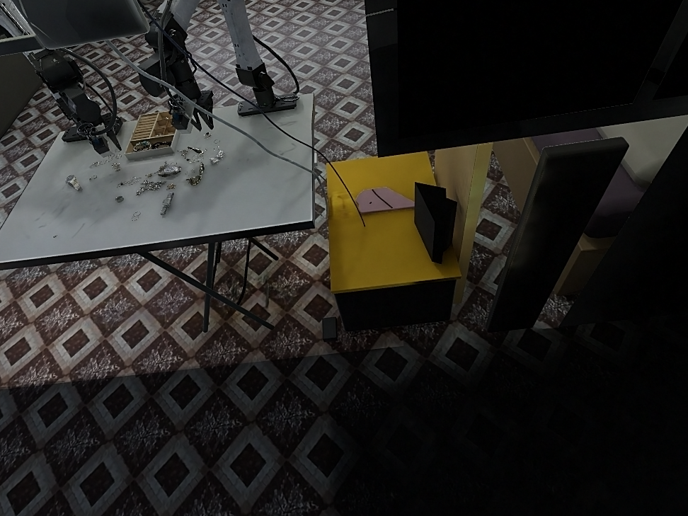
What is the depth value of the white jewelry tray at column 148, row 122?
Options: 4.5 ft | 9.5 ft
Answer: 4.5 ft
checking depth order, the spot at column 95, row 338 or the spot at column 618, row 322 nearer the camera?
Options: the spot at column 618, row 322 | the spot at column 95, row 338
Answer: the spot at column 618, row 322
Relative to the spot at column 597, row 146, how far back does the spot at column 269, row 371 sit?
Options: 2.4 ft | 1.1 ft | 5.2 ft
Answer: 2.4 ft
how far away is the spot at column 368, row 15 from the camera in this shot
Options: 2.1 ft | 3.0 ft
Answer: 2.1 ft
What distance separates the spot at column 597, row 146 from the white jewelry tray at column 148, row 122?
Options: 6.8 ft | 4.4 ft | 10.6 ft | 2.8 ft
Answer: 4.4 ft
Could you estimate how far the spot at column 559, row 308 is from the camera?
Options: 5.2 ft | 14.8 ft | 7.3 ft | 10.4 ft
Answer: 5.2 ft
